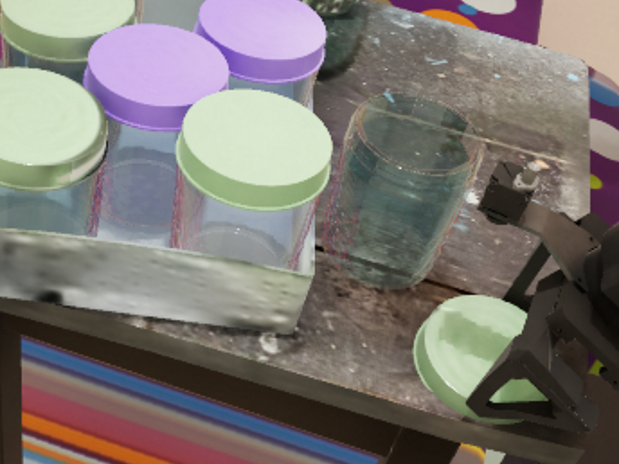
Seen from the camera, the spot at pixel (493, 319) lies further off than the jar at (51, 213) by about 9.1 centimetres.
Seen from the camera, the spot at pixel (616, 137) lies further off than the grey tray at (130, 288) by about 114.8 centimetres.
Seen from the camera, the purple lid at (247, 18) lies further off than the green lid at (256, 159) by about 11.8 centimetres.
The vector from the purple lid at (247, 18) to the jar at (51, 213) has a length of 21.3 centimetres.
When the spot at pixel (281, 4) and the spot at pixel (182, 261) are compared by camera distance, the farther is the spot at pixel (281, 4).
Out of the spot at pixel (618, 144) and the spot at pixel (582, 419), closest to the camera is the spot at pixel (582, 419).
